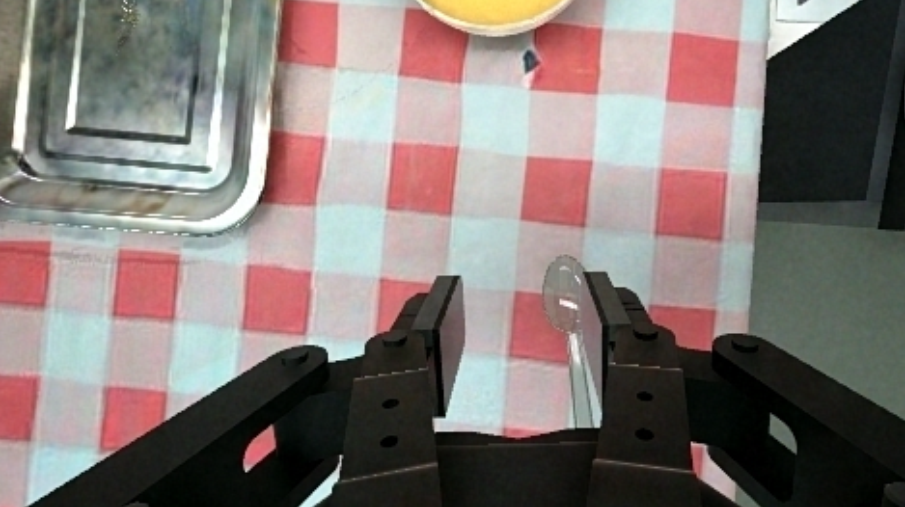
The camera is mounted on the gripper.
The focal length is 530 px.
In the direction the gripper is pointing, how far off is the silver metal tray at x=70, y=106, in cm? Approximately 19.0 cm.
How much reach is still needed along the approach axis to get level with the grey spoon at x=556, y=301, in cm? Approximately 15.5 cm.
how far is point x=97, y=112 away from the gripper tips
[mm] Approximately 323 mm.
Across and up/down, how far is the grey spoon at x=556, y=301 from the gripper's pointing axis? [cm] Right: 1.9 cm; down: 6.4 cm.
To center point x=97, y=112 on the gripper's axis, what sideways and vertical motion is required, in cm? Left: 25.8 cm; up: 4.5 cm.
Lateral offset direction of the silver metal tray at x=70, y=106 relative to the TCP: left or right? Left.
